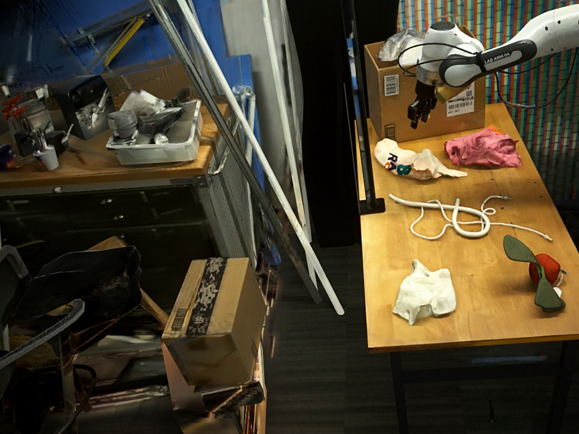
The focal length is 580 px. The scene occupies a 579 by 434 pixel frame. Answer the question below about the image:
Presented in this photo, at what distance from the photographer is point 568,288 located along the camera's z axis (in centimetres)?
150.3

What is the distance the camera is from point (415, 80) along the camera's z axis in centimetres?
205.8

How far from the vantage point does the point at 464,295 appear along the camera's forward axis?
5.067ft

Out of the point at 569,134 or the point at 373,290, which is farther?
the point at 569,134

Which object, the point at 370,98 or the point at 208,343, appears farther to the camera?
the point at 370,98

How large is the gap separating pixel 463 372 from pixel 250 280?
2.371ft

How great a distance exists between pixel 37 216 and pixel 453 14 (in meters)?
1.94

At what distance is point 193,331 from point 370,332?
534mm

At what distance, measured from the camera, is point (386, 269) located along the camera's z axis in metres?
1.68

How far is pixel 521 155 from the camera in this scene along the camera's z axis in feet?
6.59

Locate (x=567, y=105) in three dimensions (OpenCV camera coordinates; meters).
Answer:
(1.229, -0.493, 2.546)

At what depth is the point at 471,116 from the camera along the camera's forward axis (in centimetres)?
215.9

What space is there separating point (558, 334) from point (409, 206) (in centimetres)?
64.4

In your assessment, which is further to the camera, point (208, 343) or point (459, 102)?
point (459, 102)

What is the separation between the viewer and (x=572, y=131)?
103.00 inches

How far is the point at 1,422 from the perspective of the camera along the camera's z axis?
7.375 ft

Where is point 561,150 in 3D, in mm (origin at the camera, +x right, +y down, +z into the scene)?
(1262, -308, 2679)

